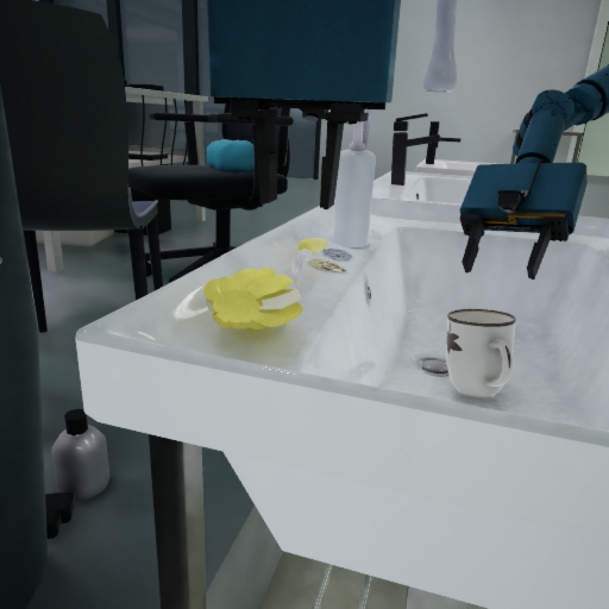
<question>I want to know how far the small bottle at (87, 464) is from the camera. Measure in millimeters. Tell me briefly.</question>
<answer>Estimated at 840 millimetres.</answer>
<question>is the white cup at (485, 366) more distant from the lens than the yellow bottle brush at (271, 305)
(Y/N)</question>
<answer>Y.</answer>
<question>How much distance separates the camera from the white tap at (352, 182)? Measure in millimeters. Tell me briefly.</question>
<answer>Maybe 628 millimetres.</answer>
